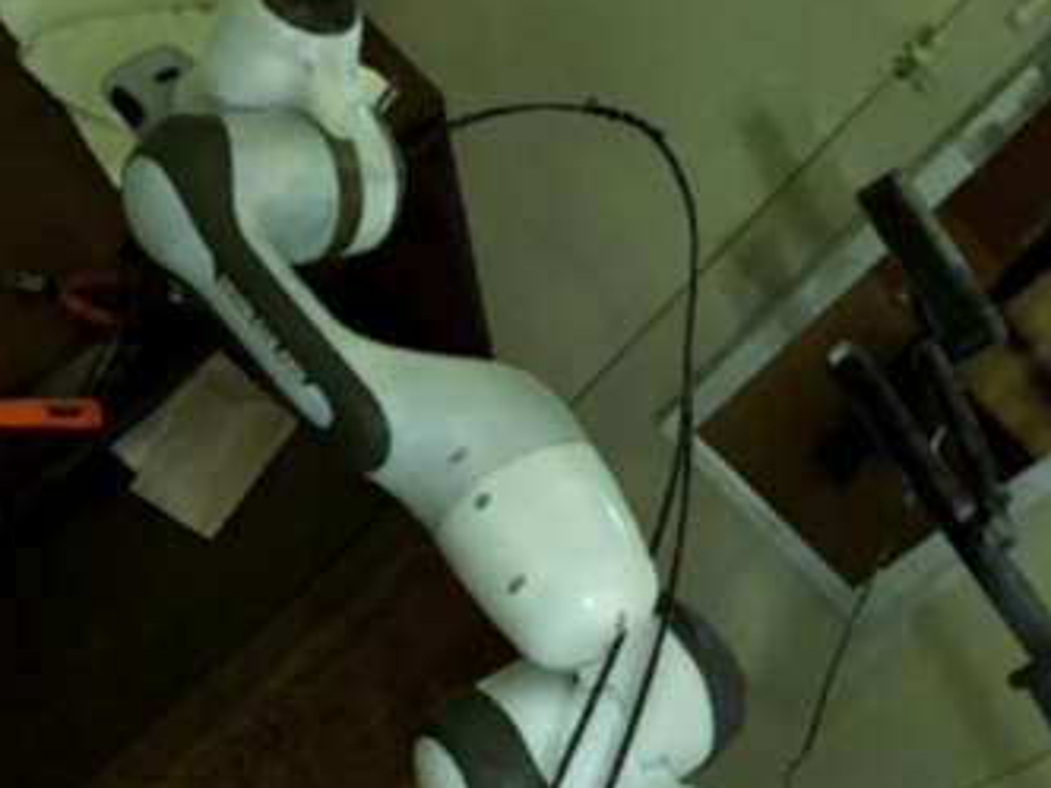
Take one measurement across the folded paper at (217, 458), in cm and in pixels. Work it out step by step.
Real size ≈ 11.5 cm
Edge pixels: (159, 405), (249, 488)
Size in pixels = √((249 − 159)² + (488 − 405)²) = 122 px
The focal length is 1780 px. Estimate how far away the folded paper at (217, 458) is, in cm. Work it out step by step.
Depth = focal length × real size / size in pixels = 1780 × 11.5 / 122 = 167.8 cm
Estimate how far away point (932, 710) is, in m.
2.336
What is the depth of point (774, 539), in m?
2.293
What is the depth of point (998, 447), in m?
2.019
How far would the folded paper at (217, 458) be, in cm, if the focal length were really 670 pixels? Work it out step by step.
Depth = focal length × real size / size in pixels = 670 × 11.5 / 122 = 63.2 cm
